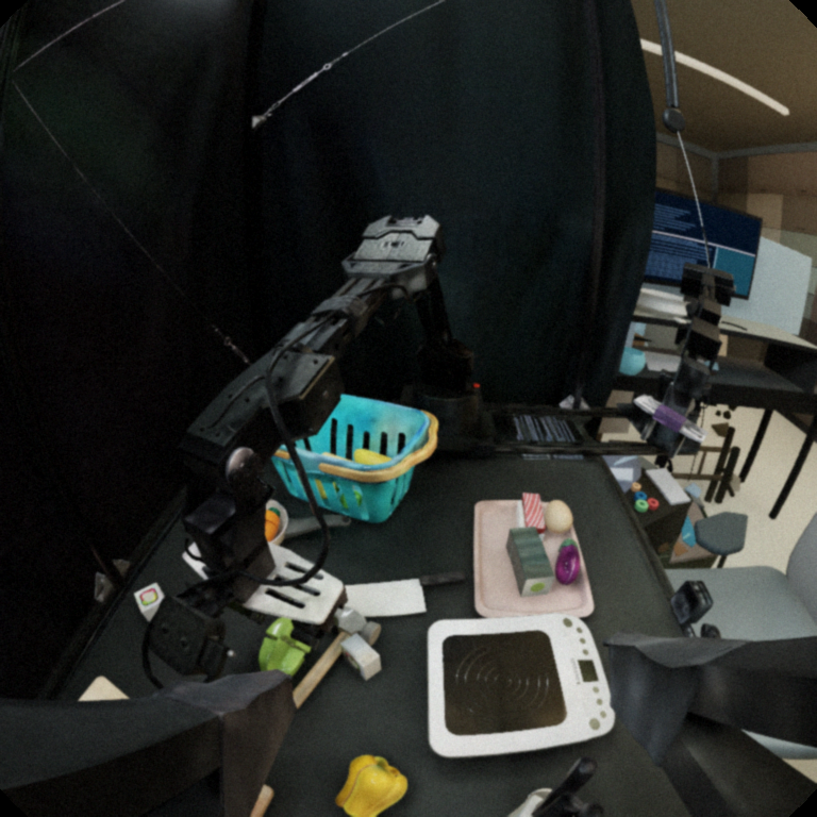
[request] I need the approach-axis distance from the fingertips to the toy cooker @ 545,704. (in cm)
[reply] 20.6 cm
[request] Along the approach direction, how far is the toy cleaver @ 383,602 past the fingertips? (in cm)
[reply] 35.7 cm
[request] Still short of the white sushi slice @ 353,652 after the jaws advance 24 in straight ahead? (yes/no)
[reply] no
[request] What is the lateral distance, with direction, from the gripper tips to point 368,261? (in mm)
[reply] left by 53 mm
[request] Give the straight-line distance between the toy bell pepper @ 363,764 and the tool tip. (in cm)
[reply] 28.1 cm
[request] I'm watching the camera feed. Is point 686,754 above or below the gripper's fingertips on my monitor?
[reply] below
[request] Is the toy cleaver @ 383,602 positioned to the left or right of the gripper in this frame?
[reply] left
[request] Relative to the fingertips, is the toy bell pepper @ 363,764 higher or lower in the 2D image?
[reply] lower
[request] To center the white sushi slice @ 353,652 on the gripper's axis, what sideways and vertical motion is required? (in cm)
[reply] left by 6.2 cm / down by 18.6 cm
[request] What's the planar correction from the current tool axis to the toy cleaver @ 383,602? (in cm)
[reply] left by 3.8 cm / down by 17.5 cm
